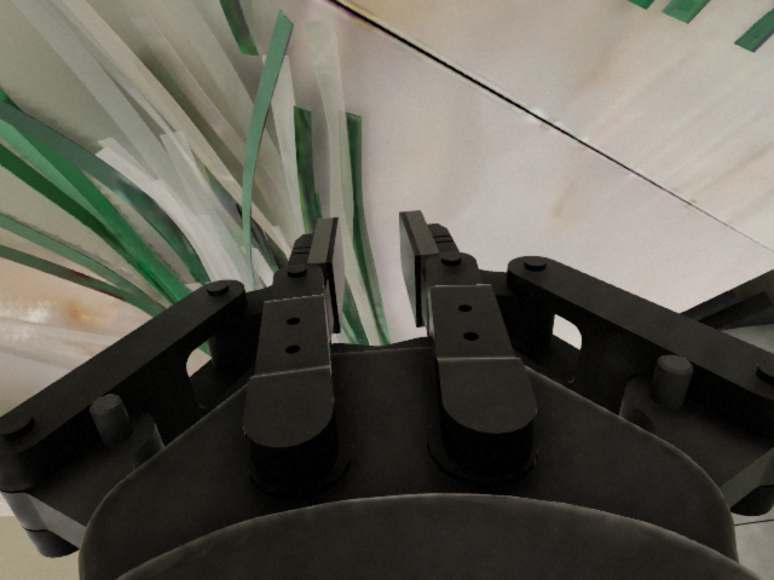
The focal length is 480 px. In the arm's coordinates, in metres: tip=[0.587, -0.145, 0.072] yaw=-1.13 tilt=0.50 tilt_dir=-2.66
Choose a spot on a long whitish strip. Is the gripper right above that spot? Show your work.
Long whitish strip: pixel (76, 64)
Going straight down, the gripper lands at: (355, 96)
Offset right in the image ~ -0.100 m
Offset up in the image ~ 0.028 m
Image right, in the arm's axes = (cos(yaw), sin(yaw)) = (cos(-1.13), sin(-1.13)) = (0.427, -0.904)
Image up, in the arm's axes = (-sin(yaw), cos(yaw)) = (0.904, 0.427)
Move = offset right * image right + offset up * image up = -0.100 * (0.427, -0.904) + 0.028 * (0.904, 0.427) = (-0.017, 0.102) m
Target = tip + move = (0.587, -0.145) + (-0.017, 0.102) = (0.570, -0.043) m
Length of the move = sqrt((-0.017)**2 + 0.102**2) = 0.103 m
Lined up (within 0.02 m)? 0.103 >= 0.02, so no
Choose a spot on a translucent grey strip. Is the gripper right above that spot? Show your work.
Translucent grey strip: pixel (242, 110)
Going straight down, the gripper lands at: (355, 96)
Offset right in the image ~ -0.046 m
Offset up in the image ~ 0.004 m
Image right, in the arm's axes = (cos(yaw), sin(yaw)) = (cos(-1.13), sin(-1.13)) = (0.427, -0.904)
Image up, in the arm's axes = (-sin(yaw), cos(yaw)) = (0.904, 0.427)
Move = offset right * image right + offset up * image up = -0.046 * (0.427, -0.904) + 0.004 * (0.904, 0.427) = (-0.016, 0.043) m
Target = tip + move = (0.587, -0.145) + (-0.016, 0.043) = (0.571, -0.102) m
Length of the move = sqrt((-0.016)**2 + 0.043**2) = 0.046 m
Lined up (within 0.02 m)? 0.046 >= 0.02, so no
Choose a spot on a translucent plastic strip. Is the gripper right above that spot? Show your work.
Translucent plastic strip: pixel (340, 158)
Going straight down, the gripper lands at: (355, 96)
Offset right in the image ~ -0.008 m
Offset up in the image ~ -0.015 m
Image right, in the arm's axes = (cos(yaw), sin(yaw)) = (cos(-1.13), sin(-1.13)) = (0.427, -0.904)
Image up, in the arm's axes = (-sin(yaw), cos(yaw)) = (0.904, 0.427)
Move = offset right * image right + offset up * image up = -0.008 * (0.427, -0.904) + (-0.015) * (0.904, 0.427) = (-0.017, 0.001) m
Target = tip + move = (0.587, -0.145) + (-0.017, 0.001) = (0.570, -0.144) m
Length of the move = sqrt((-0.017)**2 + 0.001**2) = 0.017 m
Lined up (within 0.02 m)? 0.017 < 0.02, so yes
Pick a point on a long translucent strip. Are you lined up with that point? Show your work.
Long translucent strip: pixel (51, 363)
Going straight down, the gripper lands at: (355, 96)
Offset right in the image ~ -0.254 m
Offset up in the image ~ -0.208 m
Image right, in the arm's axes = (cos(yaw), sin(yaw)) = (cos(-1.13), sin(-1.13)) = (0.427, -0.904)
Image up, in the arm's axes = (-sin(yaw), cos(yaw)) = (0.904, 0.427)
Move = offset right * image right + offset up * image up = -0.254 * (0.427, -0.904) + (-0.208) * (0.904, 0.427) = (-0.296, 0.141) m
Target = tip + move = (0.587, -0.145) + (-0.296, 0.141) = (0.291, -0.004) m
Length of the move = sqrt((-0.296)**2 + 0.141**2) = 0.328 m
Lined up (within 0.02 m)? 0.328 >= 0.02, so no
